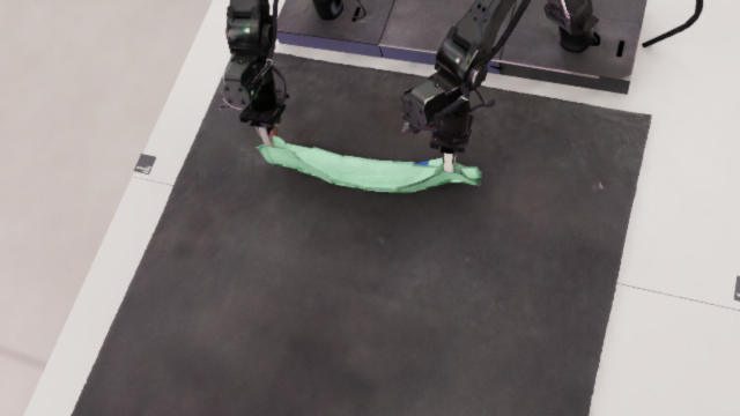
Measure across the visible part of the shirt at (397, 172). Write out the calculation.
Physical span ~ 46.0 cm
Edges: (262, 155), (481, 184)
Span in pixels = sqrt((481 - 262)**2 + (184 - 155)**2) = 221 px
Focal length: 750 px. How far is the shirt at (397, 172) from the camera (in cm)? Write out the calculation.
Depth = focal length * physical span / span in pixels = 750 * 46.0 / 221 = 156.1 cm
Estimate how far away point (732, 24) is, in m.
1.58
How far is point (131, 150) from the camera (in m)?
2.69
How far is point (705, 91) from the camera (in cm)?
153.3
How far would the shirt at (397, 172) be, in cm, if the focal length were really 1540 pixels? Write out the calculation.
Depth = focal length * physical span / span in pixels = 1540 * 46.0 / 221 = 320.5 cm
